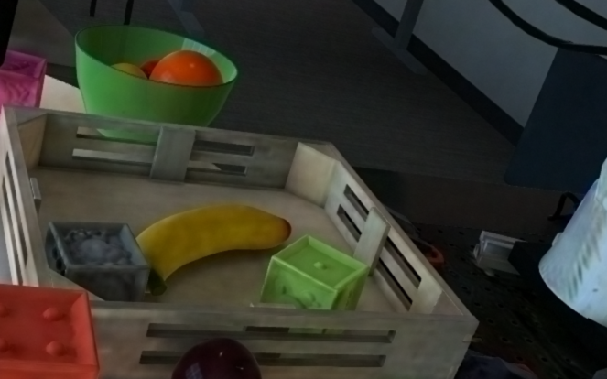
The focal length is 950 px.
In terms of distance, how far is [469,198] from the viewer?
1.106 meters

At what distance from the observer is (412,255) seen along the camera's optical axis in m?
0.731

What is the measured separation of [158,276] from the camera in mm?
629

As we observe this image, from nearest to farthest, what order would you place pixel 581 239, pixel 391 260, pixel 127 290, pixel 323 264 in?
pixel 127 290
pixel 323 264
pixel 391 260
pixel 581 239

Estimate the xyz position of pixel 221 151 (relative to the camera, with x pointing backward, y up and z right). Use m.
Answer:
(-0.847, 0.034, -0.074)

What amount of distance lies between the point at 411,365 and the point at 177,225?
194 mm

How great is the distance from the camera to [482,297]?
0.875m

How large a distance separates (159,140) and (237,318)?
26.8cm

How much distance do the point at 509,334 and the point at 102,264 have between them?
0.395m

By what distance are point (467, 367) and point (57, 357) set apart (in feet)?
1.286

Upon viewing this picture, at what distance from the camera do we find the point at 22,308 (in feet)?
1.299

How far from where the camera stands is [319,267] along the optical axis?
2.185 feet

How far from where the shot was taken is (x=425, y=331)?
2.128 feet

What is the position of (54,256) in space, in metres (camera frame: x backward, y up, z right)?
(-0.605, -0.043, -0.160)

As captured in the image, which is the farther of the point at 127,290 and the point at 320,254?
the point at 320,254

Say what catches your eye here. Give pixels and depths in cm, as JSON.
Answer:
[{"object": "yellow banana", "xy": [225, 230], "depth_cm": 71.9}]

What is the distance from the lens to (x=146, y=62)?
3.022ft

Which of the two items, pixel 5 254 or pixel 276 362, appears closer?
pixel 276 362
